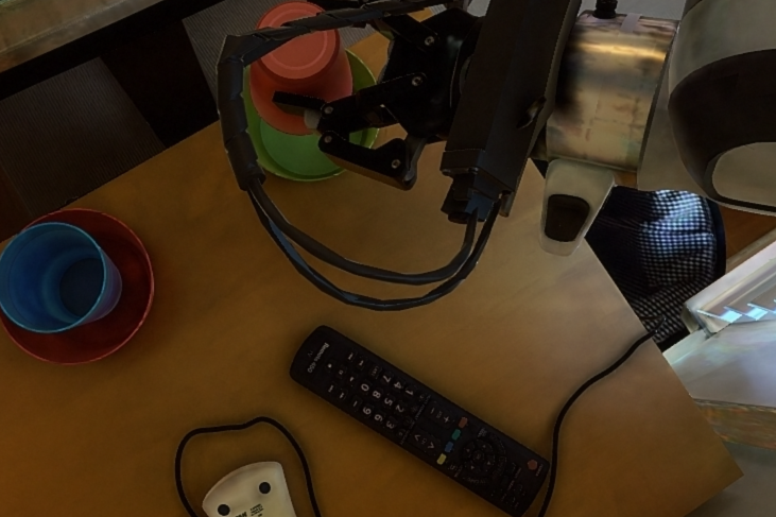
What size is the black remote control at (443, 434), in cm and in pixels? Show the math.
True span ≈ 21.6 cm
Opposite edges: (301, 346), (538, 493)
Span in pixels = √((538 − 301)² + (493 − 346)²) = 279 px
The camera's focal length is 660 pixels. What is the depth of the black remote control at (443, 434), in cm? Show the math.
Depth = focal length × true span ÷ span in pixels = 660 × 21.6 ÷ 279 = 51.1 cm
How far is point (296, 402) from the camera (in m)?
0.54
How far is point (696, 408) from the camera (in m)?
0.55
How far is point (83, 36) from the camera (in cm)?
67.0
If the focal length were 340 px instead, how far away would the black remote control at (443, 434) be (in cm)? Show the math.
Depth = focal length × true span ÷ span in pixels = 340 × 21.6 ÷ 279 = 26.3 cm
